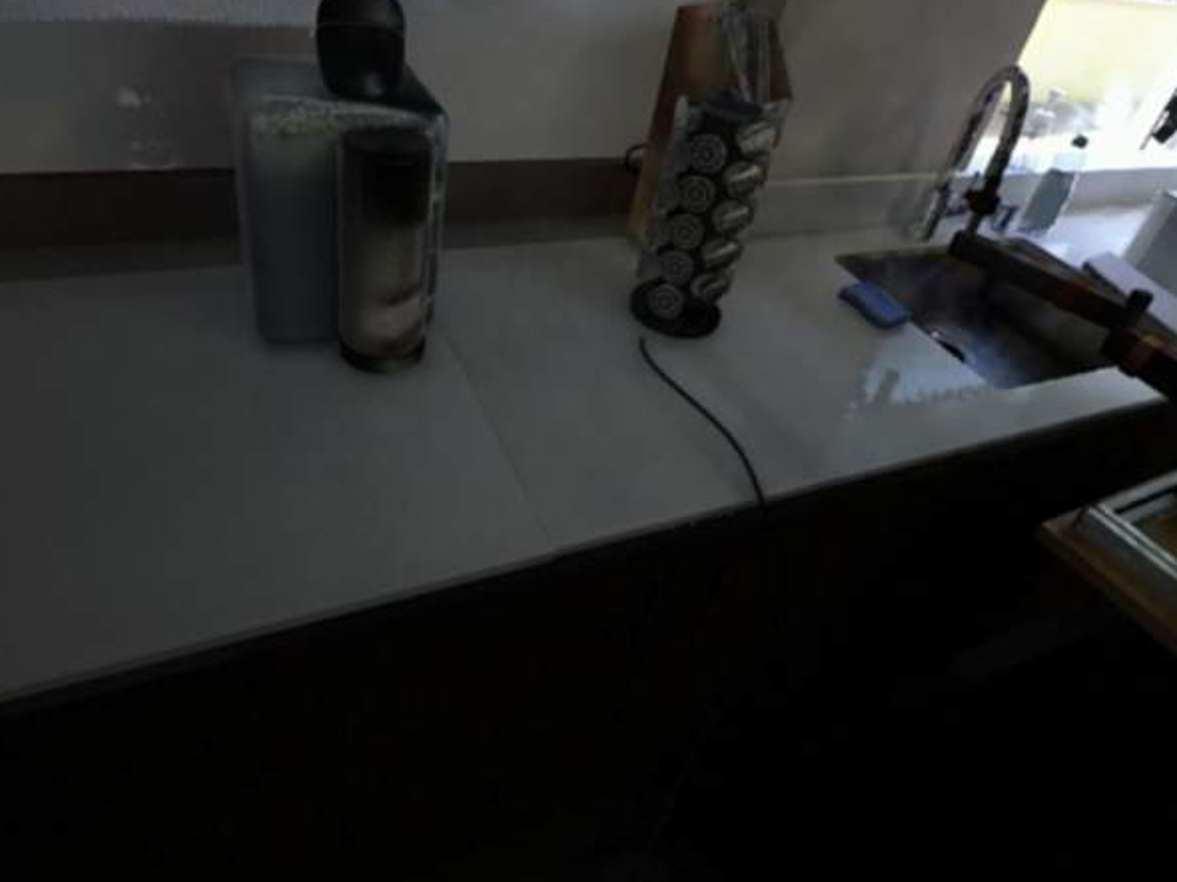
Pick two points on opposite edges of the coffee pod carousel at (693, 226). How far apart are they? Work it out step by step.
True span ≈ 36.5 cm
Edges: (659, 332), (738, 90)
Span in the image = sqrt((738 - 659)^2 + (332 - 90)^2) = 255 px
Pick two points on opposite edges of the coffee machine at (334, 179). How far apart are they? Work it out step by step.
True span ≈ 25.3 cm
Edges: (235, 188), (446, 170)
Span in the image = sqrt((446 - 235)^2 + (188 - 170)^2) = 212 px
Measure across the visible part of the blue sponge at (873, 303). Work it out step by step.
True span ≈ 10.8 cm
Edges: (850, 285), (900, 324)
Span in the image = sqrt((900 - 850)^2 + (324 - 285)^2) = 63 px
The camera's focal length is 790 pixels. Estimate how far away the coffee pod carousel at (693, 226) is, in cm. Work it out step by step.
Distance from the camera = focal length * true span / span in the image = 790 * 36.5 / 255 = 113.1 cm
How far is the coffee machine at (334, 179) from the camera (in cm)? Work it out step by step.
Distance from the camera = focal length * true span / span in the image = 790 * 25.3 / 212 = 94.3 cm
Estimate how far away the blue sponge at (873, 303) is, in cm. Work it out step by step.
Distance from the camera = focal length * true span / span in the image = 790 * 10.8 / 63 = 135.4 cm
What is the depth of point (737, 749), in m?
1.590
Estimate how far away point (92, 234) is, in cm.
115.0
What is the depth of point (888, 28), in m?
1.417
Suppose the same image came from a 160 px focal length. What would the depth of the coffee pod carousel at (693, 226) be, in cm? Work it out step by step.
Distance from the camera = focal length * true span / span in the image = 160 * 36.5 / 255 = 22.9 cm
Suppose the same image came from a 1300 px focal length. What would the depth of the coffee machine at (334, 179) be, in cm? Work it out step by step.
Distance from the camera = focal length * true span / span in the image = 1300 * 25.3 / 212 = 155.1 cm
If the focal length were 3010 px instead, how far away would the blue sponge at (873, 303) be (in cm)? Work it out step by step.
Distance from the camera = focal length * true span / span in the image = 3010 * 10.8 / 63 = 516.0 cm
